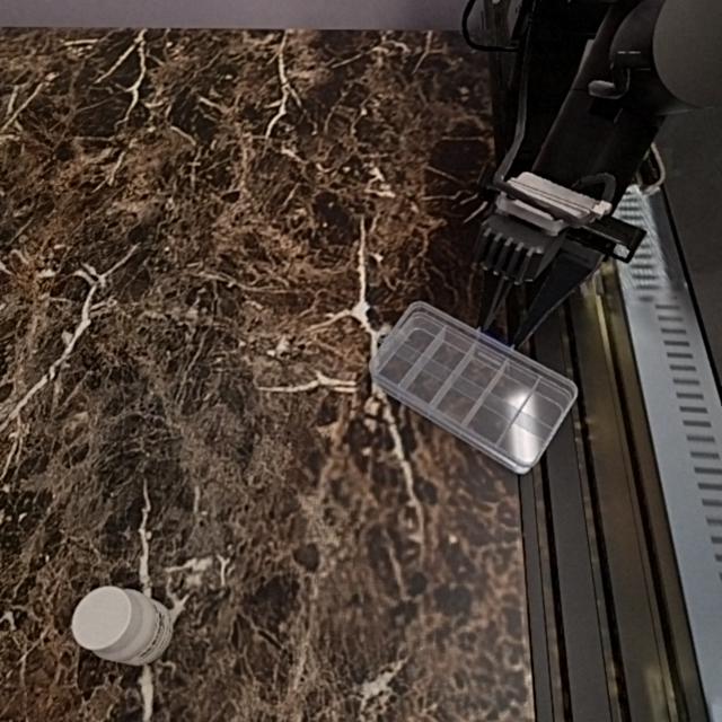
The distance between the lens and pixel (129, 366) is 421 millimetres.
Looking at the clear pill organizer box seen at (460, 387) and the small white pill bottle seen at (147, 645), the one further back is the clear pill organizer box.
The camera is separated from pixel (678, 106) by 257 millimetres.
